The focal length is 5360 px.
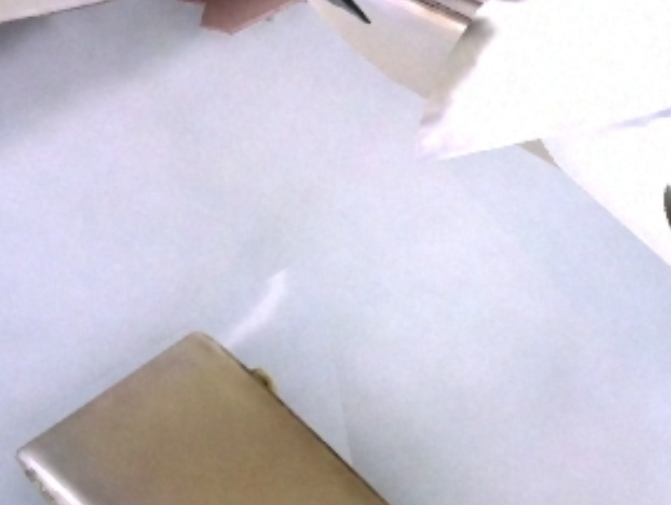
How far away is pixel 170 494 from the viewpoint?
106.4 cm

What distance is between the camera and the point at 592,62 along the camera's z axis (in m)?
0.946

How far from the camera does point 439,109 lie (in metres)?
0.952

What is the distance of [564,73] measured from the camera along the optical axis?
0.946 meters

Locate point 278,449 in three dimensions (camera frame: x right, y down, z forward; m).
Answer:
(-0.011, 0.039, 1.065)

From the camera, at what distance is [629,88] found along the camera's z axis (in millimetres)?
941

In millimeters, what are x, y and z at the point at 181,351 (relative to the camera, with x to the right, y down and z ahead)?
(-31, 20, 1087)

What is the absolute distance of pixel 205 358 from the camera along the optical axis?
3.553ft

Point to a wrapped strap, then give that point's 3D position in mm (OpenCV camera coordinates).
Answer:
(618,109), at (50, -25, 939)

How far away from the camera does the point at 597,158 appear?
954mm

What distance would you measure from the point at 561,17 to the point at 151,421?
163 mm

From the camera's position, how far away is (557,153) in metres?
0.981
